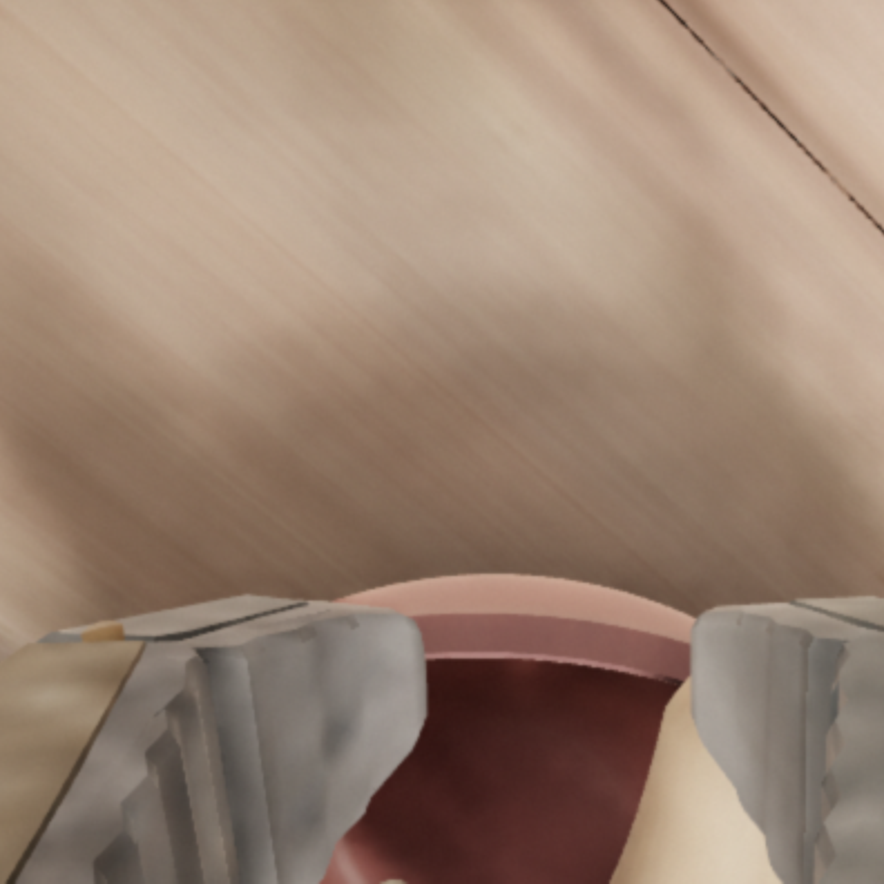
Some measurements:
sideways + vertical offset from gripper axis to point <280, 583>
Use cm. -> left 5.2 centimetres and down 3.8 centimetres
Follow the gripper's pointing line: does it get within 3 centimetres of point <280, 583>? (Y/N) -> N
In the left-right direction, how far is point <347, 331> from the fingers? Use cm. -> left 3.8 centimetres
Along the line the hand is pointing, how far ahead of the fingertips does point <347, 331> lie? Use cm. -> 9.1 centimetres
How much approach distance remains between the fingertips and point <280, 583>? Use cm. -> 9.3 centimetres
